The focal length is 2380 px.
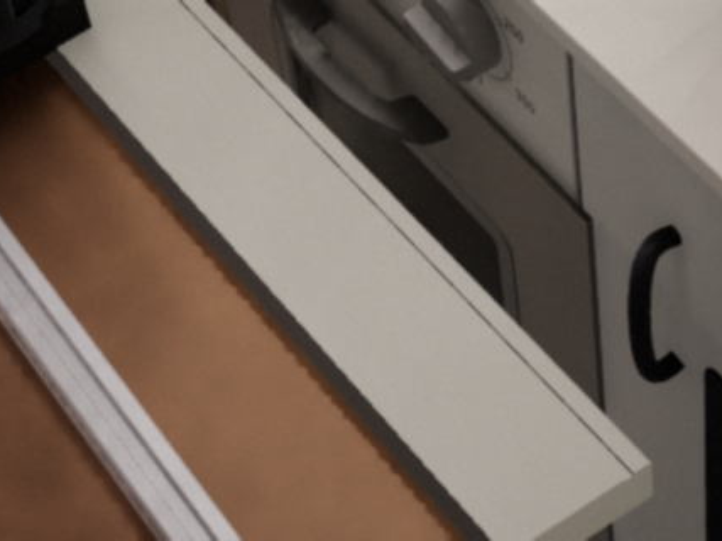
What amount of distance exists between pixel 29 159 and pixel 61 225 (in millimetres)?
39

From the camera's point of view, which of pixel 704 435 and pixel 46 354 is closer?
pixel 46 354

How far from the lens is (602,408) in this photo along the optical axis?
106.3 centimetres

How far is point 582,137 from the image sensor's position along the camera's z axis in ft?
3.054

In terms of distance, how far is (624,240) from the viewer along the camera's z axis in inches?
37.26

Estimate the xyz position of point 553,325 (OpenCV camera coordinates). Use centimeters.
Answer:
(8.6, 2.4, 105.9)

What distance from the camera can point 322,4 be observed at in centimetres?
110.9

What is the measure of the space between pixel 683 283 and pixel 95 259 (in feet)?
0.738

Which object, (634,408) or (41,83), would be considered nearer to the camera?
(41,83)

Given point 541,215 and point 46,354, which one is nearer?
point 46,354

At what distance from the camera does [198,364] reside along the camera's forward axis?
0.861 m

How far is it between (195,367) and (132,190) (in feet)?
0.303

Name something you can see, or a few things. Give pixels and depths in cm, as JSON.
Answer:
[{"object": "oven knob", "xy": [440, 26], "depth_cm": 96.2}]

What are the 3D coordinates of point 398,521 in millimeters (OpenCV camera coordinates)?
(13, 85, 809)

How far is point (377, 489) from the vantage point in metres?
0.818

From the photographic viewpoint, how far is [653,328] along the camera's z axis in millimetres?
967

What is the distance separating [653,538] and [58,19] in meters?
0.373

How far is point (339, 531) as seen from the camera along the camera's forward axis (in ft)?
2.655
